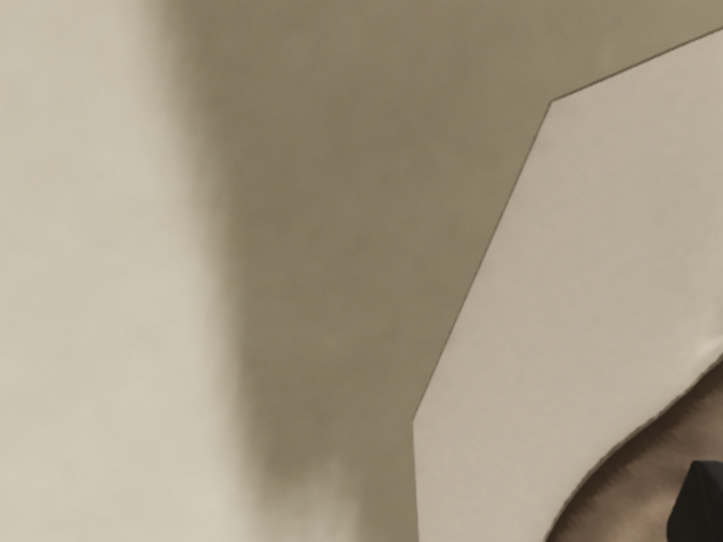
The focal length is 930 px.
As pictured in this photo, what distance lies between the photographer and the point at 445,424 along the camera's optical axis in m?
0.372

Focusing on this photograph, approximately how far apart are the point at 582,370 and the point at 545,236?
6.0 centimetres

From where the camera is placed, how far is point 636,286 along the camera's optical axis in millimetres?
331

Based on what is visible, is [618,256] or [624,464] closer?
[618,256]

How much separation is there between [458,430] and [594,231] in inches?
3.96

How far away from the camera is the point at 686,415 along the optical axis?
0.354 meters

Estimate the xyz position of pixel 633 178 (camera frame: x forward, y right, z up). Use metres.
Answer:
(0.310, 0.089, 0.031)

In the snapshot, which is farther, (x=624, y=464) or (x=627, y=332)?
(x=624, y=464)

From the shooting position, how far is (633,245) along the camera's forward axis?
32.3 cm

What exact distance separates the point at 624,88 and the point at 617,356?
0.104 meters

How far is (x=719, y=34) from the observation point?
28.2cm

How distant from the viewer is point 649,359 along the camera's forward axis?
348 millimetres

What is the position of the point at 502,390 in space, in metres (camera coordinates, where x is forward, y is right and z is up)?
(0.360, 0.053, -0.045)

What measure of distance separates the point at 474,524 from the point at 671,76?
20.5 cm

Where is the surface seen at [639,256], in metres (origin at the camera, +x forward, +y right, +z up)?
(0.325, 0.095, 0.005)

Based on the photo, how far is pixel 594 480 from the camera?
0.378m

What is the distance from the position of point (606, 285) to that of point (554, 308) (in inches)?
0.78

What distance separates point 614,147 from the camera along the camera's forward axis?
0.997ft

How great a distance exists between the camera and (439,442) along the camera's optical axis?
377mm

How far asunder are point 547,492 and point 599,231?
0.122 metres
